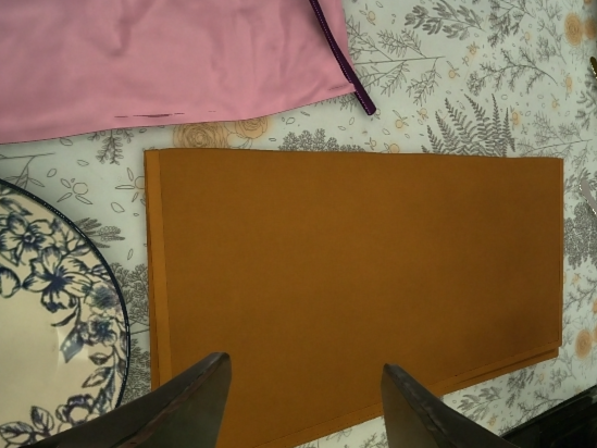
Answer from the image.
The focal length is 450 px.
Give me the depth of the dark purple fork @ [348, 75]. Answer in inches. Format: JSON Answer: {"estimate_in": 15}
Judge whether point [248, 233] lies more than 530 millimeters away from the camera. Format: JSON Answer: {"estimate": false}
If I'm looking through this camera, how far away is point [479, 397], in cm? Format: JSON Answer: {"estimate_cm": 48}
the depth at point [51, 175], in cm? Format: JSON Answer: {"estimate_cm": 28}
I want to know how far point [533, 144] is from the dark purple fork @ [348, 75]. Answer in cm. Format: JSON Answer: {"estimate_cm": 27}
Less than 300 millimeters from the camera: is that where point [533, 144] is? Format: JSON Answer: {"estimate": false}
